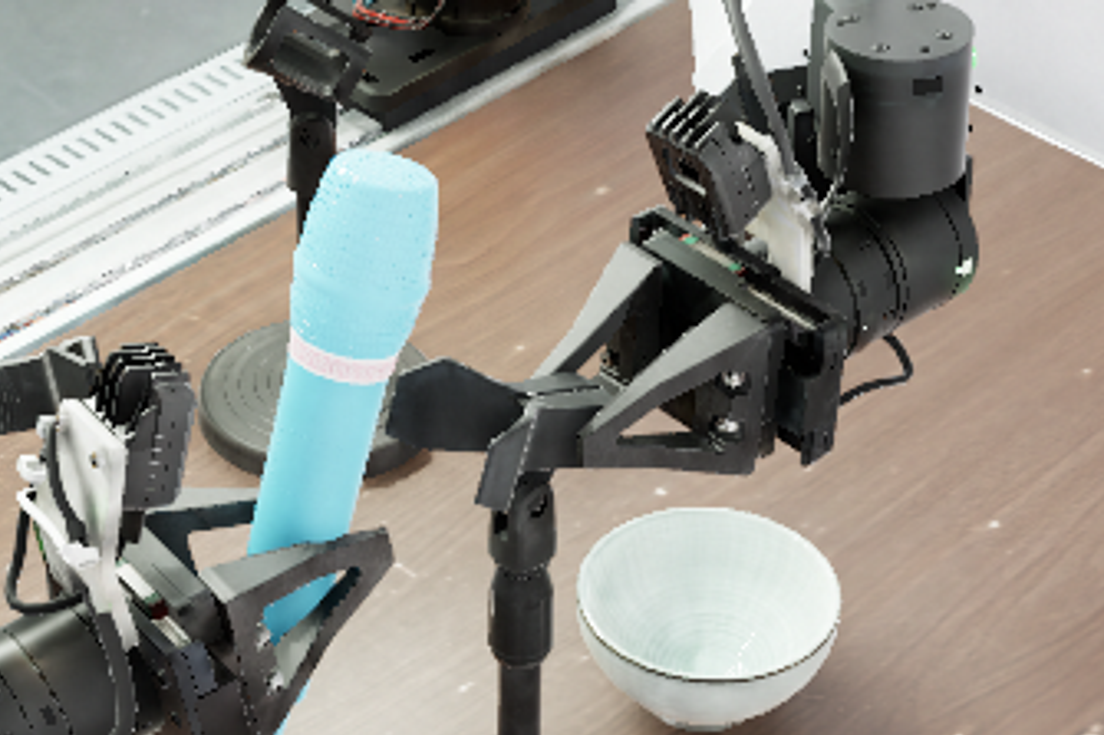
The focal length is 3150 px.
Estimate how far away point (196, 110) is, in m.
1.68
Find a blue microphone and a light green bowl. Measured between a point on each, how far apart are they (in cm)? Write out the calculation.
Blue microphone: at (337, 324), depth ≈ 103.8 cm
Light green bowl: at (729, 641), depth ≈ 135.5 cm
Offset across the image ≈ 18.6 cm
Depth offset = 135.5 - 103.8 = 31.7 cm
Straight-line distance = √(offset across the image² + depth offset²) = √(18.6² + 31.7²) = 36.8 cm
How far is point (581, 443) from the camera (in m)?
1.13
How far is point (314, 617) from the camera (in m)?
1.09
